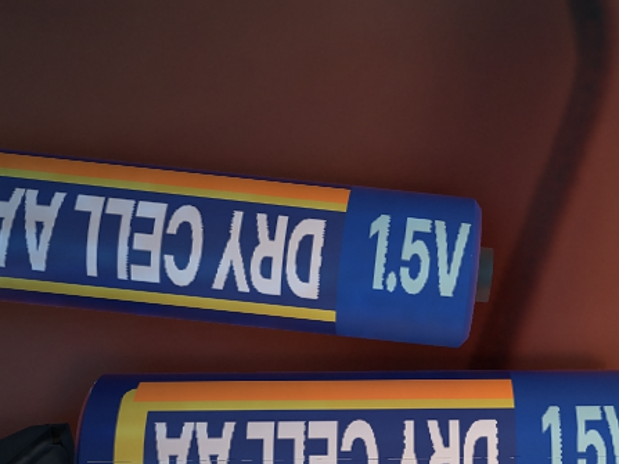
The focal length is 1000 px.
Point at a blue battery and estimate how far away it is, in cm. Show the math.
Location: (342, 241)
Edge pixels: (232, 325), (248, 174)
Span in pixels = sqrt((248 - 232)^2 + (325 - 174)^2) = 152 px
True span: about 1.3 cm
Depth = focal length * true span / span in pixels = 1000 * 1.3 / 152 = 8.6 cm
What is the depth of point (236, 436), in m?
0.084
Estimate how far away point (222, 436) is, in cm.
8.4
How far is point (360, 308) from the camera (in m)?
0.086
